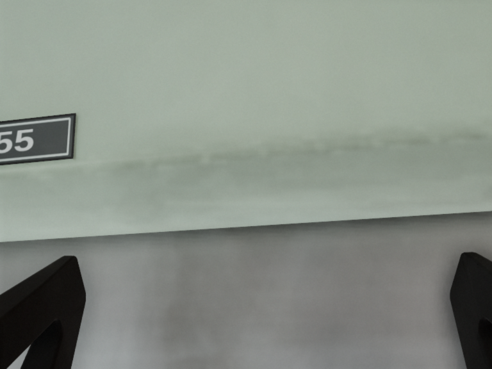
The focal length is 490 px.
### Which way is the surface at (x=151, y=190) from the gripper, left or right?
Left

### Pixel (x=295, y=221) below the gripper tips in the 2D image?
No

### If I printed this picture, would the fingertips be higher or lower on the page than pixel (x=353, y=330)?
Higher

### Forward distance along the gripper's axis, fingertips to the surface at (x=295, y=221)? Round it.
0.02 m

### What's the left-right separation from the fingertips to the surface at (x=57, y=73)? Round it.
0.05 m to the left

